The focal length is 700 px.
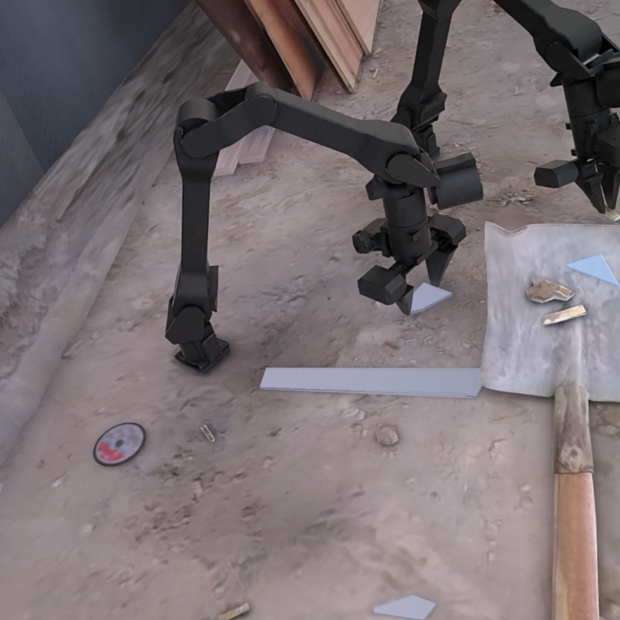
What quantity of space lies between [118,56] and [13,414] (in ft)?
2.830

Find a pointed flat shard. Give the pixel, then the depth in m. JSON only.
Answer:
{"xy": [416, 606], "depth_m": 0.717}

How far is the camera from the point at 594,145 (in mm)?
995

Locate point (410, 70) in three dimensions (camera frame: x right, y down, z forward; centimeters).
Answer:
(24.7, -58.5, 170.6)

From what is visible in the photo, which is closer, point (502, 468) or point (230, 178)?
point (502, 468)

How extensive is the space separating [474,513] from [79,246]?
87.6 centimetres

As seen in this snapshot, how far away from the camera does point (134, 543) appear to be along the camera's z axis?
85.9 centimetres

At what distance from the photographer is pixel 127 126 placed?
1514 mm

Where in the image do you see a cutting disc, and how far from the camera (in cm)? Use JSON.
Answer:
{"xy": [117, 447], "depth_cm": 98.7}

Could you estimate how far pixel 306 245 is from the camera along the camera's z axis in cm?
127.0

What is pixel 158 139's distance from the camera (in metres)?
1.640

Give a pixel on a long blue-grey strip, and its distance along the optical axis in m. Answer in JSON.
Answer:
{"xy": [463, 388], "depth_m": 0.925}

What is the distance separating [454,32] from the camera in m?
1.827

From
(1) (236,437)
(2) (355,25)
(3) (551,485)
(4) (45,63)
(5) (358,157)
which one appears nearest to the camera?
(3) (551,485)

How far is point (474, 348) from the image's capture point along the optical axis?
98.4 centimetres

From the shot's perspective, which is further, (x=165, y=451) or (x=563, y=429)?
(x=165, y=451)

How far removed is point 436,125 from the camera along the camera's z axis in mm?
1510

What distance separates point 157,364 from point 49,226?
33.8 cm

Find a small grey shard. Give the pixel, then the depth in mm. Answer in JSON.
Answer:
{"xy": [426, 294], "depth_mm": 1063}

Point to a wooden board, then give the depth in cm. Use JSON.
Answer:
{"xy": [337, 40], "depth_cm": 168.7}

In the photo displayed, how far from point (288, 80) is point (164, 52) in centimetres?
32.1

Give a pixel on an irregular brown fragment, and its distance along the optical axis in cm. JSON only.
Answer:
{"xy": [558, 291], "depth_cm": 93.8}

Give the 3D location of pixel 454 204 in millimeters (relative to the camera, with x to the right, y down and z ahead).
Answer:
(192, -141, 927)
